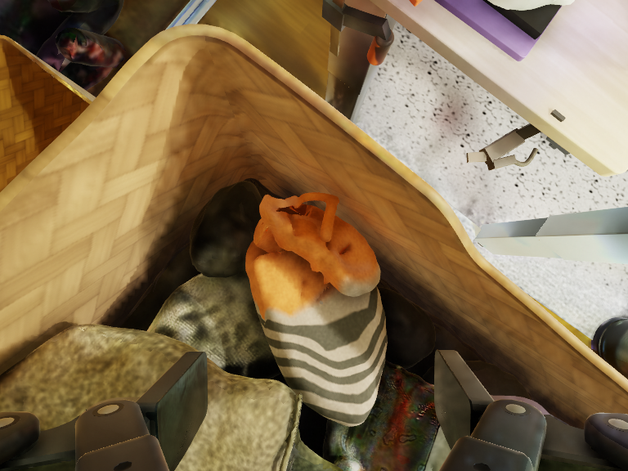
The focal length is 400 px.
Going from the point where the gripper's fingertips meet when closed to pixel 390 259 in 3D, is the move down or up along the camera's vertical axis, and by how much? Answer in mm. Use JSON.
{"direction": "up", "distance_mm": 33}

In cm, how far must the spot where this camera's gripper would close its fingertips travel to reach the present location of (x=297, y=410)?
3.8

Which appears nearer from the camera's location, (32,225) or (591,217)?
(32,225)

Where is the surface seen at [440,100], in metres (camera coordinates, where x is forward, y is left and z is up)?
(1.530, -0.495, 0.529)

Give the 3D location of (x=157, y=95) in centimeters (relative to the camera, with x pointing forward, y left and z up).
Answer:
(12.6, 4.8, 4.3)

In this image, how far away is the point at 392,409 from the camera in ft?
0.659

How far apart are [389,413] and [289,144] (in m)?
0.142

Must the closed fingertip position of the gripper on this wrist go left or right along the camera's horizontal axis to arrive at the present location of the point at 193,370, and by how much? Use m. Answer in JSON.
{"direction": "left", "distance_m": 0.039}

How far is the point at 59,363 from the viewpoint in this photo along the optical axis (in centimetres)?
16.9

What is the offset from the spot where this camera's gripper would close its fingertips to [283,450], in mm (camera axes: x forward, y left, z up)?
(26, 16, -42)

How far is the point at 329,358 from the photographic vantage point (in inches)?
7.27

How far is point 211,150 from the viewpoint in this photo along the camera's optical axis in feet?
0.632

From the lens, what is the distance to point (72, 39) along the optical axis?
122.7 centimetres

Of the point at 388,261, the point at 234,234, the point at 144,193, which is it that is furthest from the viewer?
the point at 388,261

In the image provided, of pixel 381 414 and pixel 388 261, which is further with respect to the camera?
pixel 388 261

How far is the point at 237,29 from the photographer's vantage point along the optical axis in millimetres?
1533

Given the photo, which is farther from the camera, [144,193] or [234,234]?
[234,234]

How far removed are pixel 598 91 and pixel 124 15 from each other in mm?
1604

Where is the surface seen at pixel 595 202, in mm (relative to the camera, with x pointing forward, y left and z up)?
(1532, -1130, 133)

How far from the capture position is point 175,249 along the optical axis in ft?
0.868

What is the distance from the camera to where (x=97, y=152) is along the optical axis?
0.121 metres

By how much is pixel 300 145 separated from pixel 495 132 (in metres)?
1.601

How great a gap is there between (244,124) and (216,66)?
0.167ft

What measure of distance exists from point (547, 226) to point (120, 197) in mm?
1121

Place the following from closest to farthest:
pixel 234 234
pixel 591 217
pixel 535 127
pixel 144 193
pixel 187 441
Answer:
pixel 187 441, pixel 144 193, pixel 234 234, pixel 535 127, pixel 591 217

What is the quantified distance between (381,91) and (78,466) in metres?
1.605

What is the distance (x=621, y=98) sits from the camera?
0.523 meters
